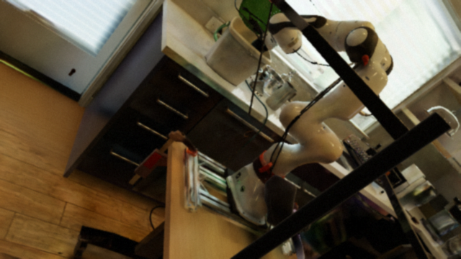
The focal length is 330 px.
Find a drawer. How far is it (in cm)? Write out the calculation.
Location: (171, 115)
Opposite edges: (139, 94), (192, 127)
Span in pixels = sqrt((192 - 139)^2 + (127 - 94)^2) = 62 px
Actual span ≈ 30.6 cm
Distance from the camera = focal length * actual span / span in pixels = 330 * 30.6 / 62 = 162.9 cm
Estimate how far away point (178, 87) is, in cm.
146.3
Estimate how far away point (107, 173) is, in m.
1.717
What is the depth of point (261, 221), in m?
1.152
